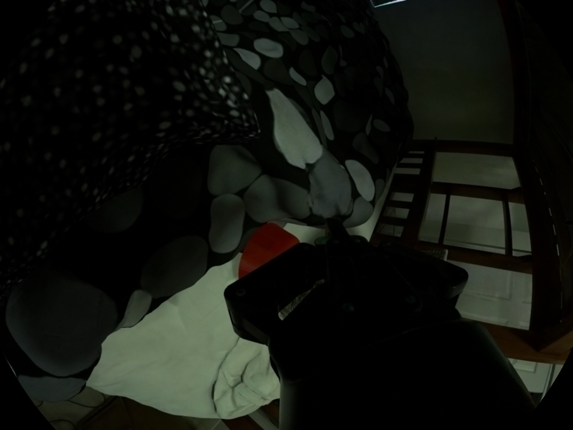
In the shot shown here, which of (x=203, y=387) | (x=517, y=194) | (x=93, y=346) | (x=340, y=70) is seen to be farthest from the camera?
(x=517, y=194)

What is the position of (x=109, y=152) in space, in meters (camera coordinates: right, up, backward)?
(-0.082, 0.029, -0.074)

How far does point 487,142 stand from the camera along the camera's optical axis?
30.44 inches

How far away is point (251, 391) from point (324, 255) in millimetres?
422

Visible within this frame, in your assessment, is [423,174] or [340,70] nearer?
[340,70]

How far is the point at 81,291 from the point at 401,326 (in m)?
0.187

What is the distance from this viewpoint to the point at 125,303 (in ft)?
0.461

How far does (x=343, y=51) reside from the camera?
0.489m

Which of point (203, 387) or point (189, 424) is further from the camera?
point (189, 424)

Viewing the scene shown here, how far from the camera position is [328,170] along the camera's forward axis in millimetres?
303

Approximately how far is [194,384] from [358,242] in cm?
41.3

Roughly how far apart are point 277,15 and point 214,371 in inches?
27.78

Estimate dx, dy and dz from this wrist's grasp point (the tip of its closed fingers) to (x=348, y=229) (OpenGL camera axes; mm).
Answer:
(134, -29, -404)

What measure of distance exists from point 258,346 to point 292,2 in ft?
2.630

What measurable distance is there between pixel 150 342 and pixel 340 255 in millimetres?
327

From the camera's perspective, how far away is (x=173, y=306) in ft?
0.881

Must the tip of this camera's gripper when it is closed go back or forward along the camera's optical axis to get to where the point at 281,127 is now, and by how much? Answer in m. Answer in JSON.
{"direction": "forward", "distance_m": 0.062}

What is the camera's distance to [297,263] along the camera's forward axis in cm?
10.9

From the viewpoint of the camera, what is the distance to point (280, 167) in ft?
0.847

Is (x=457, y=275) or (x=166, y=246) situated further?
(x=166, y=246)

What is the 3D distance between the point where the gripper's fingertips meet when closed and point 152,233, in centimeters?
16.0

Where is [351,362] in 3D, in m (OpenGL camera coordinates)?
(0.014, -0.032, -0.038)

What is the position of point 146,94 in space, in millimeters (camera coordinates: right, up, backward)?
(-63, 54, -73)

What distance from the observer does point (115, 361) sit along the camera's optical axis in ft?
0.671

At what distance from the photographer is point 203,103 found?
4.11 inches

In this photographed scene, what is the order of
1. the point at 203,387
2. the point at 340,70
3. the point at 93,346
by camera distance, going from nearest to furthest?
1. the point at 93,346
2. the point at 203,387
3. the point at 340,70

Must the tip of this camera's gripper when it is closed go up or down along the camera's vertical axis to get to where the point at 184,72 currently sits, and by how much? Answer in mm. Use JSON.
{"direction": "up", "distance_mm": 83}
